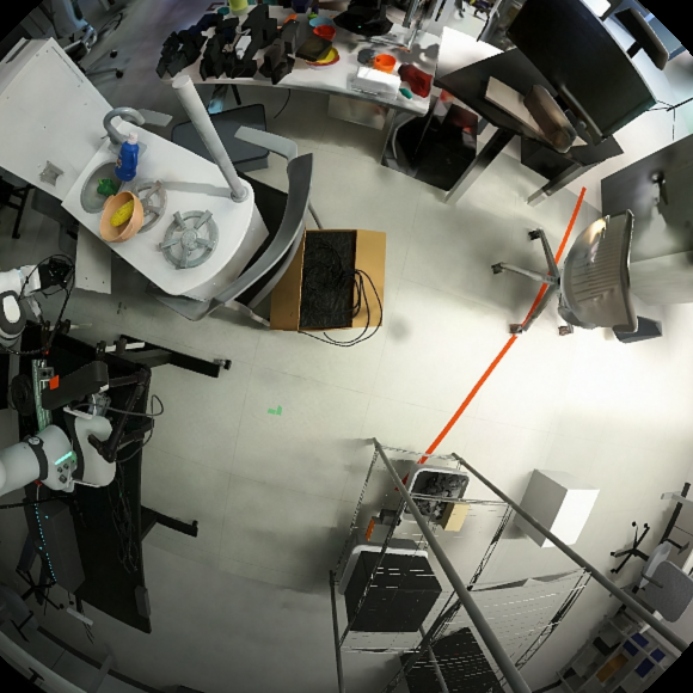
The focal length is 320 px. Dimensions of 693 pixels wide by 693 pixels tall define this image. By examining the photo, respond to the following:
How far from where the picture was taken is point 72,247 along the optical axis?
788mm

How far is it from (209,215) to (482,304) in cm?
144.0

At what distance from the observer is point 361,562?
1216 mm

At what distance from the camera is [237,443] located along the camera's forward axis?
1497 millimetres

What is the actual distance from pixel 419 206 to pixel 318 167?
0.580 m

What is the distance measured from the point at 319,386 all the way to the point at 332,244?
684mm

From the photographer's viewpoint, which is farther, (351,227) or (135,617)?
(351,227)

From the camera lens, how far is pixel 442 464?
1603mm

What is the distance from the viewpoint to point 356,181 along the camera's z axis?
1.514 metres

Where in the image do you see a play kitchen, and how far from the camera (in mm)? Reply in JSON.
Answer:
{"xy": [46, 160], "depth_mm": 427}

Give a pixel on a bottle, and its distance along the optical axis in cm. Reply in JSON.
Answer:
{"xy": [241, 6], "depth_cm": 77.8}

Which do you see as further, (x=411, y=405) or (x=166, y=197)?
(x=411, y=405)

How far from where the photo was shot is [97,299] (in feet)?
4.575

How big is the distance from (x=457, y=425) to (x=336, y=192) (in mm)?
1391

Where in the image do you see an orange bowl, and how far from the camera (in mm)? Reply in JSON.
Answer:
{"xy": [112, 234], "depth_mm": 552}

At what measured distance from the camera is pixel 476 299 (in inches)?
62.67

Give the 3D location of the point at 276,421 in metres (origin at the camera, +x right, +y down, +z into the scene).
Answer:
(-0.347, 0.371, 1.513)

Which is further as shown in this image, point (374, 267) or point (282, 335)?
point (282, 335)

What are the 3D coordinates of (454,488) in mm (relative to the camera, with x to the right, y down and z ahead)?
(530, 689, 1373)

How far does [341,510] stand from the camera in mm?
1559
